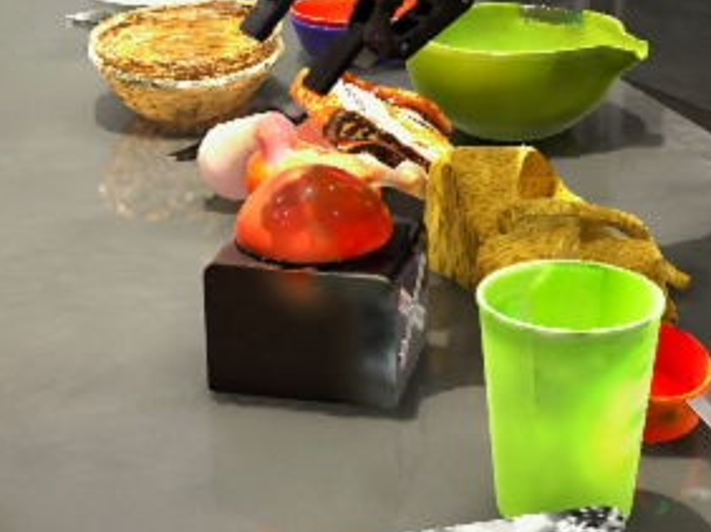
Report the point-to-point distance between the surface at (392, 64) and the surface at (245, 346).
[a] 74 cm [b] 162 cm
[a] 74 cm
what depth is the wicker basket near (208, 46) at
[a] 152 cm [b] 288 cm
[a] 152 cm
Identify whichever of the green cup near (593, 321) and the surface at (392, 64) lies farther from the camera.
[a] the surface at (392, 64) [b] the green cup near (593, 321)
[a] the surface at (392, 64)
